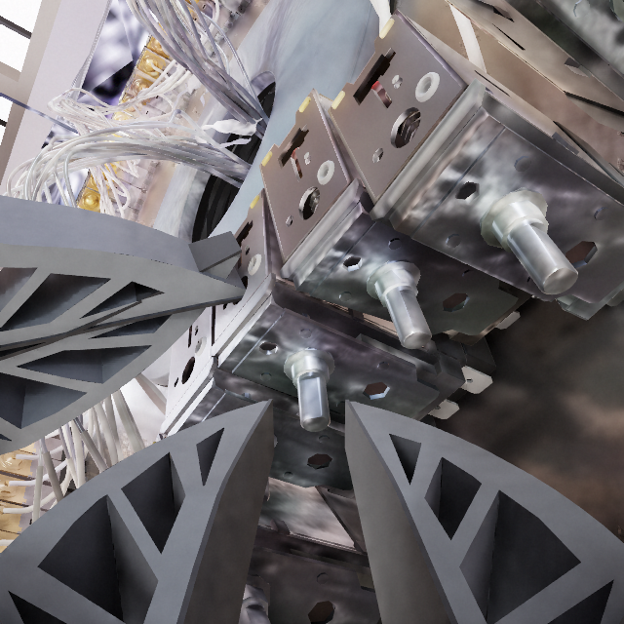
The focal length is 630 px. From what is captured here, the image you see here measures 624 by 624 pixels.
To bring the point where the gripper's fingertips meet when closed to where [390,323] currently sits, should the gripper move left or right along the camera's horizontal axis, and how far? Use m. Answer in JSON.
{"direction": "right", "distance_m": 0.018}

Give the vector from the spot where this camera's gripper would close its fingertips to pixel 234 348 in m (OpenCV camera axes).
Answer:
(-0.015, -0.020, 0.006)

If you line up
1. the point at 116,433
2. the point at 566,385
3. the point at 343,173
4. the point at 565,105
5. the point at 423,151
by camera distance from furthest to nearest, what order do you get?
1. the point at 116,433
2. the point at 565,105
3. the point at 566,385
4. the point at 343,173
5. the point at 423,151

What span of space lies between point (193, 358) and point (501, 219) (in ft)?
0.261

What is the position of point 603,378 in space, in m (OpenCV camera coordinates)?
(0.061, 0.014, 0.131)

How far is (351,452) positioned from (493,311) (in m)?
0.047

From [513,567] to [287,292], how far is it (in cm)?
6.5

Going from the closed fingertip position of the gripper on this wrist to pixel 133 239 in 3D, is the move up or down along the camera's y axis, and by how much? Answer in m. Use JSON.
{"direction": "up", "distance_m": 0.042}

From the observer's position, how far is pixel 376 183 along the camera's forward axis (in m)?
0.100

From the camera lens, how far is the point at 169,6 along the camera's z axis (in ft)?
0.956

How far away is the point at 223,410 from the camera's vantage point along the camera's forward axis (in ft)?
0.435

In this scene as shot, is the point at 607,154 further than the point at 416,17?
No

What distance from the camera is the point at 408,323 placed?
0.362 feet

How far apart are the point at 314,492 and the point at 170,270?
69mm

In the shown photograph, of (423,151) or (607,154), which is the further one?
(607,154)

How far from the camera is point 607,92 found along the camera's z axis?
112mm

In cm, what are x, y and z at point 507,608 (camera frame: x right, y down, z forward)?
(2.5, 3.8, 8.0)

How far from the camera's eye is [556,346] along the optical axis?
5.69 inches

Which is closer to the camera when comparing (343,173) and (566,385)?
(343,173)

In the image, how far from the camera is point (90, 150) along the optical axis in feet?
1.029

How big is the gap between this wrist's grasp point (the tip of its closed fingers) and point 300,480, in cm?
3.4

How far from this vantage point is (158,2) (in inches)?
11.53

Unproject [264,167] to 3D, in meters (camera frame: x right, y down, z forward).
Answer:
(-0.011, -0.032, 0.140)

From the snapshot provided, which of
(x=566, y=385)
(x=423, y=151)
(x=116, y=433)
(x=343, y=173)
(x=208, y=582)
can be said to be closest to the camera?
(x=208, y=582)

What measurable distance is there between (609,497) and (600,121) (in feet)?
0.262

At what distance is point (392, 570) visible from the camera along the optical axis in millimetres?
81

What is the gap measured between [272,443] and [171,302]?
0.113 ft
